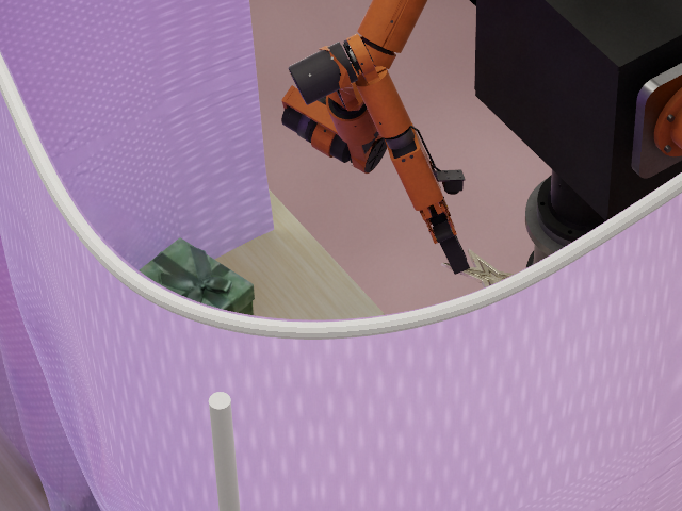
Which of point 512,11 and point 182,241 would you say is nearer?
point 512,11

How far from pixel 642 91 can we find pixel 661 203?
23.58 inches

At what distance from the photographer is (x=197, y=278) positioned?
3.84m

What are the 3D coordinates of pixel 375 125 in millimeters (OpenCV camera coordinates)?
(44, -164, 3405)

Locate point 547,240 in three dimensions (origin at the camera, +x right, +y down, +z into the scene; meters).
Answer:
(0.270, -0.020, 3.545)

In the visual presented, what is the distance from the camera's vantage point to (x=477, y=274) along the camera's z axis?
139.25 inches

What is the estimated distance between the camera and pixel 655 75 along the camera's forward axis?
10.505ft

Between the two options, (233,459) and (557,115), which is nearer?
(233,459)

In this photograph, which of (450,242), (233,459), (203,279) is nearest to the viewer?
(233,459)

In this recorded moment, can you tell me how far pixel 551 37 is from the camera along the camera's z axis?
128.08 inches

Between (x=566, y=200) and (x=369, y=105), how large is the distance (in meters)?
0.30

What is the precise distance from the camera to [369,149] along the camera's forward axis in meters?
3.61

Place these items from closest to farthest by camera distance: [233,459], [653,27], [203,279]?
[233,459] → [653,27] → [203,279]

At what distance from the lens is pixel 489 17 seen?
336.6 centimetres

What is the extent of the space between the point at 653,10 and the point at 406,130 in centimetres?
38.7

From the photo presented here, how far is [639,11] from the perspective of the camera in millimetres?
3208

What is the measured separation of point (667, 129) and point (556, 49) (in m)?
0.17

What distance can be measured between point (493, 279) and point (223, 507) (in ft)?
3.52

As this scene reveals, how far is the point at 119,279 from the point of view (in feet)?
8.30

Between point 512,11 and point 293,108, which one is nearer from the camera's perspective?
point 512,11

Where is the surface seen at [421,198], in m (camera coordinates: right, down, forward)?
(0.102, -0.072, 3.425)

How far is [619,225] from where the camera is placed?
2.55 meters

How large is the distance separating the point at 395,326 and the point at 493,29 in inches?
38.04
